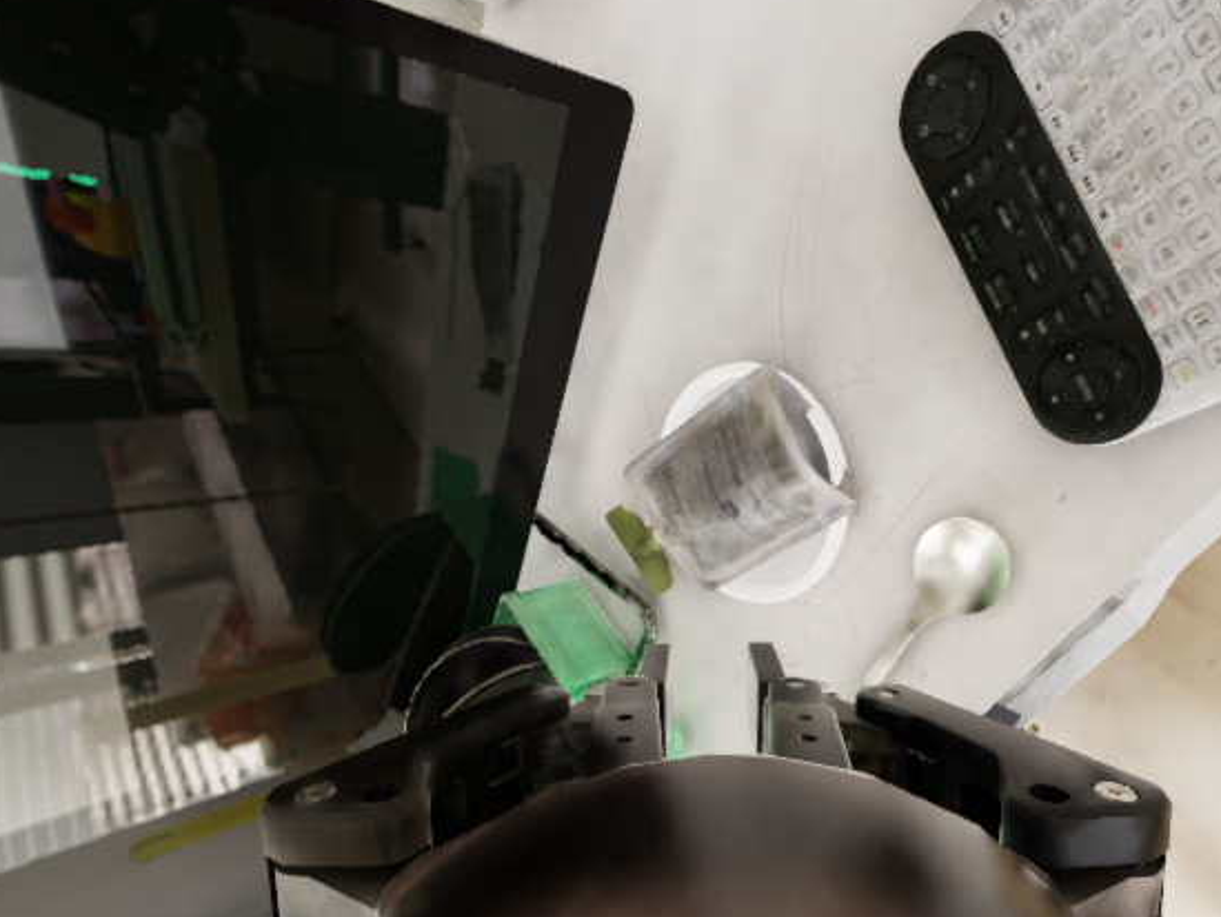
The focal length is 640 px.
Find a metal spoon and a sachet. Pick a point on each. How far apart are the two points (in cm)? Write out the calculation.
Metal spoon: at (962, 580), depth ≈ 25.4 cm
Sachet: at (753, 500), depth ≈ 27.7 cm
Offset in the image plane ≈ 8.8 cm
Depth offset = 27.7 − 25.4 = 2.3 cm
Distance = √(offset in the image plane² + depth offset²) = √(8.8² + 2.3²) = 9.1 cm
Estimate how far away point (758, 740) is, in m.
0.151
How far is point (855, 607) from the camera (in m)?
0.295
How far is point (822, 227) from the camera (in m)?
0.261
